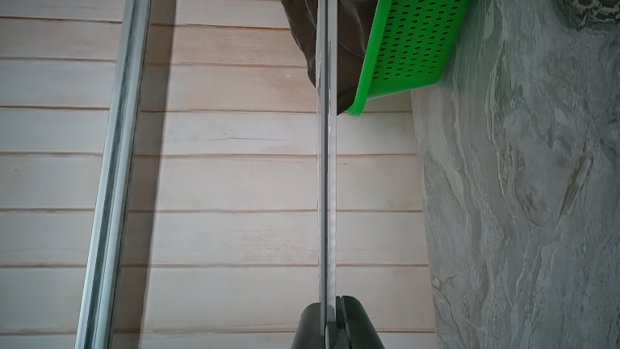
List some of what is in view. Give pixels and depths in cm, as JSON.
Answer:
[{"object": "clear set square", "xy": [329, 203], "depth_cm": 8.2}, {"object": "green basket", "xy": [415, 77], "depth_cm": 53.1}]

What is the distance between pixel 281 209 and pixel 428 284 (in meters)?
0.201

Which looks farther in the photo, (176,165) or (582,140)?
(176,165)

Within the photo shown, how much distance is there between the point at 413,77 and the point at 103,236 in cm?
38.2

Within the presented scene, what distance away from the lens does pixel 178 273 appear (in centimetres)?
58.8

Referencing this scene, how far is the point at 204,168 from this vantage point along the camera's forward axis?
64.1 centimetres

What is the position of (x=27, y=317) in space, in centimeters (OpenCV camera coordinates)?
(-31.4, 15.9, 55.5)

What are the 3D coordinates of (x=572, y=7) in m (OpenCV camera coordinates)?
(0.170, -0.108, 0.323)

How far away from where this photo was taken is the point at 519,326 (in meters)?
0.379

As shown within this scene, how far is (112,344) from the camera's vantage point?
55.1 cm

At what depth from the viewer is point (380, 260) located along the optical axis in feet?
1.994

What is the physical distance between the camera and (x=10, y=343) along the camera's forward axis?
54.3cm

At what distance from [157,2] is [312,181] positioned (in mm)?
354

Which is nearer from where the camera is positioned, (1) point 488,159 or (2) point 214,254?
(1) point 488,159

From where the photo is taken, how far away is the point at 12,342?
544mm

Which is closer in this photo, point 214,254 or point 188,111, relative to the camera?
point 214,254

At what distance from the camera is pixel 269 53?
715 millimetres

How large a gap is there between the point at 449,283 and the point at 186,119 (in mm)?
390
